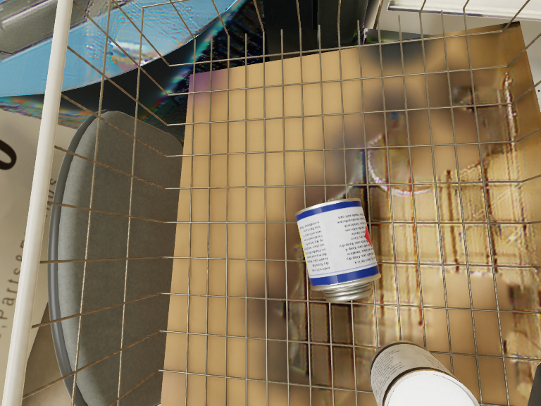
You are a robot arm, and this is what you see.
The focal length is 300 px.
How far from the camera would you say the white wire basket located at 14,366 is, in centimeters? 20.3 cm.
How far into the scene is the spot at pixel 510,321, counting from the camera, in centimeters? 29.5 cm.
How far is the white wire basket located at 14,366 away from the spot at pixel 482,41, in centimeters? 52.3 cm.
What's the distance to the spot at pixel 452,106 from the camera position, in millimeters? 334 mm.
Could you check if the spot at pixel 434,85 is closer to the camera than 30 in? Yes.
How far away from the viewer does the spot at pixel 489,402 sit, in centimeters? 28.7 cm.
